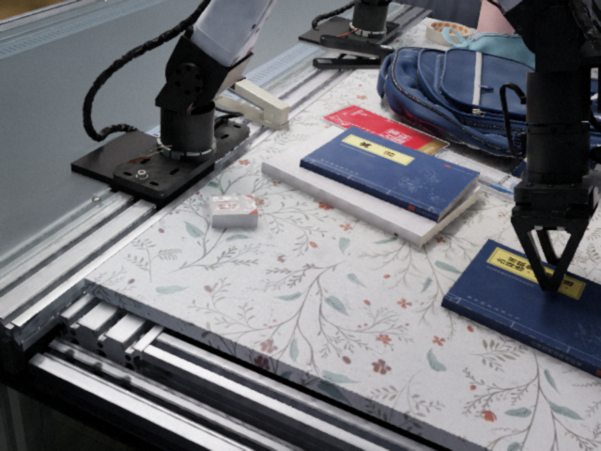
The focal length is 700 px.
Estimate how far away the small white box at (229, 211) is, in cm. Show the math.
True span ≈ 6.4 cm
Endpoints: (203, 212), (262, 210)
Apparent span = √((262 − 203)² + (212 − 210)²) = 59 px
Depth = focal length × true span ÷ apparent span = 700 × 6.4 ÷ 59 = 75.9 cm
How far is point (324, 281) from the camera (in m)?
0.68
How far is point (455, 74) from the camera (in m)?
1.04
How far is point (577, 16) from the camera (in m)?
0.56
